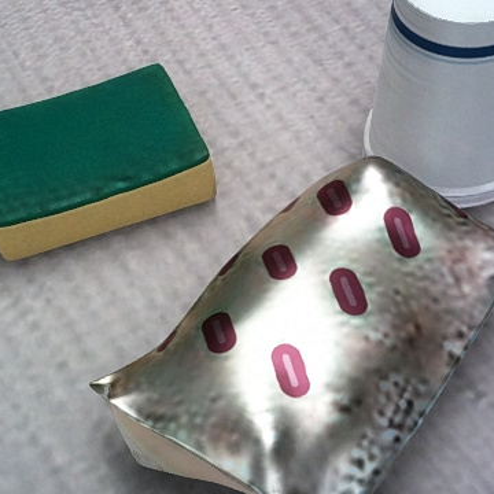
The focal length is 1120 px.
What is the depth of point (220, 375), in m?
0.38
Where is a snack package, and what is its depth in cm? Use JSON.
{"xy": [271, 412], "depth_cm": 36.5}
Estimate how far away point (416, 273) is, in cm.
40.3
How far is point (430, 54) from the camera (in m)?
0.42
